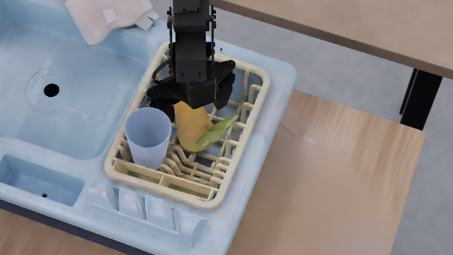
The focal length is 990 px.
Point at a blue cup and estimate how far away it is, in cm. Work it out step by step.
Pixel: (149, 138)
Endpoints: (124, 131), (168, 142)
Span in pixels = √((168 − 124)² + (142 − 131)²) = 45 px
True span ≈ 4.8 cm
Distance = focal length × true span / span in pixels = 990 × 4.8 / 45 = 105.6 cm
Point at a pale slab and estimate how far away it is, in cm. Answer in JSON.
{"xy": [109, 0], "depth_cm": 114.7}
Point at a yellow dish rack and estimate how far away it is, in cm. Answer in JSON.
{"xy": [193, 195], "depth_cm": 103.5}
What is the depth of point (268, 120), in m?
1.095
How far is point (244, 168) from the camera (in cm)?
106.3
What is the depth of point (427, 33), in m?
1.306
